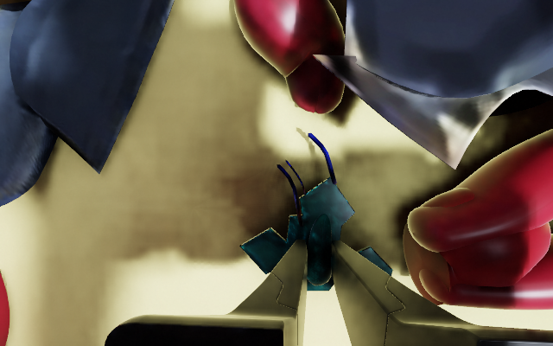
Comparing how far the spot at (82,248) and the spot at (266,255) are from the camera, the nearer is the spot at (266,255).
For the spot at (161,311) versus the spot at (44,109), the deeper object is the spot at (161,311).
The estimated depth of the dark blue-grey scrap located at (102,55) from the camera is 10.6 cm.
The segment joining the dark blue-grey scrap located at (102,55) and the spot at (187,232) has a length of 9.7 cm.
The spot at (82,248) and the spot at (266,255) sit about 11.2 cm from each other.
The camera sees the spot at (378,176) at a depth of 11.3 cm.
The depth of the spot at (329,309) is 12.4 cm.
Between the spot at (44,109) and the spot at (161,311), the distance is 12.6 cm.
